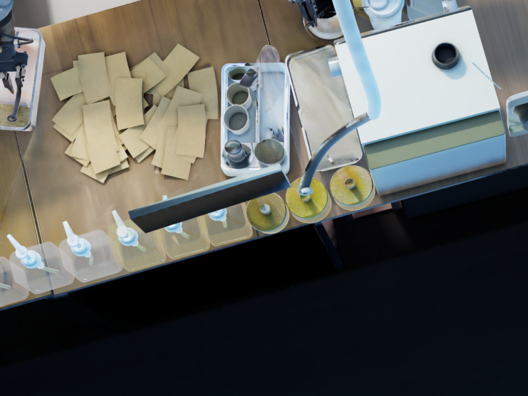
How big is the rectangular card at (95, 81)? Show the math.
Real span ≈ 11.4 cm
Opposite edges: (89, 53), (99, 100)
Span in pixels = sqrt((99 - 89)^2 + (100 - 53)^2) = 48 px
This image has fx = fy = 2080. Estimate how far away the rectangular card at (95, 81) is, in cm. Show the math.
Depth = focal length * real span / span in pixels = 2080 * 11.4 / 48 = 494.0 cm
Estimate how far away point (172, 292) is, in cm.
501.3
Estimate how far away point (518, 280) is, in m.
5.245
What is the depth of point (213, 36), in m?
4.688
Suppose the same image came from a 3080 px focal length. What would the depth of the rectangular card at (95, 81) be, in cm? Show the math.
Depth = focal length * real span / span in pixels = 3080 * 11.4 / 48 = 731.5 cm
